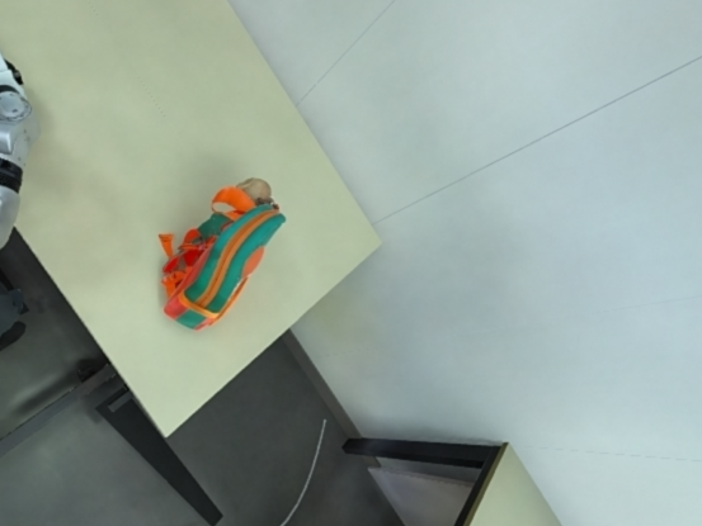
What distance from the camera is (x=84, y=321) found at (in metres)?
0.608

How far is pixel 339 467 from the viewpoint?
176.9 centimetres

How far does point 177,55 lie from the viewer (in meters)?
0.918

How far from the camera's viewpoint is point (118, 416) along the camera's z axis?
3.911 ft

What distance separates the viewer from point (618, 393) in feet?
3.635

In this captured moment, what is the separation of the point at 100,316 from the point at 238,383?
996mm

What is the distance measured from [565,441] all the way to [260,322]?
3.051 ft

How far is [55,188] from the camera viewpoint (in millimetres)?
635

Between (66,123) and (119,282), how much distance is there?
33.6 cm

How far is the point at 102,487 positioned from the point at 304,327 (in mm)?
925

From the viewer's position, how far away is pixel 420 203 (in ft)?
3.665

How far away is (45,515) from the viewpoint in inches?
38.31

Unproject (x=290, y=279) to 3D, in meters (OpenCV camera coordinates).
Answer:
(-0.162, 0.042, 0.955)

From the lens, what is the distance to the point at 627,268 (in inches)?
38.04

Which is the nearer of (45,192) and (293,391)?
(45,192)

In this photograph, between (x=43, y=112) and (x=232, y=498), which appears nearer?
(x=43, y=112)

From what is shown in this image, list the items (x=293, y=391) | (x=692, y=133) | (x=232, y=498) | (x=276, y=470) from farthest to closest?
1. (x=293, y=391)
2. (x=276, y=470)
3. (x=232, y=498)
4. (x=692, y=133)

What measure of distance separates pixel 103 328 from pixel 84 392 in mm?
629

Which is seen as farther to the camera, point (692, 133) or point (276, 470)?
point (276, 470)

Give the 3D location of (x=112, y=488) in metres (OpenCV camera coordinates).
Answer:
(-0.782, 0.743, 1.119)

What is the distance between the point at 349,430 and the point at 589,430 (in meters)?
0.929

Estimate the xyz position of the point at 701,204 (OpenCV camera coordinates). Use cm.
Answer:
(56.7, -9.5, 86.4)

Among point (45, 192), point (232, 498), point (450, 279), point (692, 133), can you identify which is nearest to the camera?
point (45, 192)
